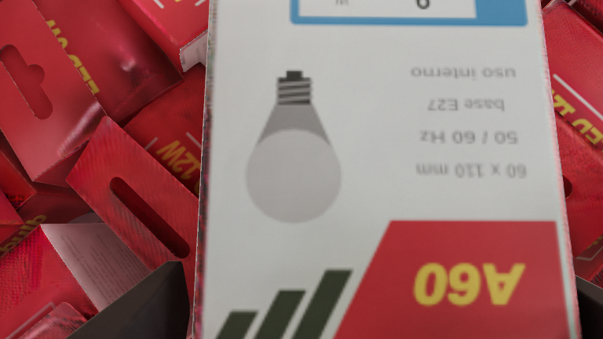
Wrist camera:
<question>Compare the point at <66, 106> with the point at <429, 129>: which one is closer to the camera?</question>
<answer>The point at <429, 129>.</answer>
<question>depth of the point at <314, 120>
Measure in centimetres. No need to be exact.</question>
<answer>7 cm.</answer>
<question>Range to the point at <475, 102>? Measure in centimetres. No need to be exact.</question>
<answer>7 cm.</answer>
<question>Let me know the depth of the point at <414, 48>. Measure in centimetres. No need to be exact.</question>
<answer>8 cm.</answer>
<question>What is the direct line distance between the point at <66, 106> and the point at <475, 102>? Measure in centimetres. No need to be exact.</question>
<answer>12 cm.</answer>
<question>please estimate depth for the point at <522, 103>
Measure in centimetres. No need to be exact.</question>
<answer>7 cm.</answer>
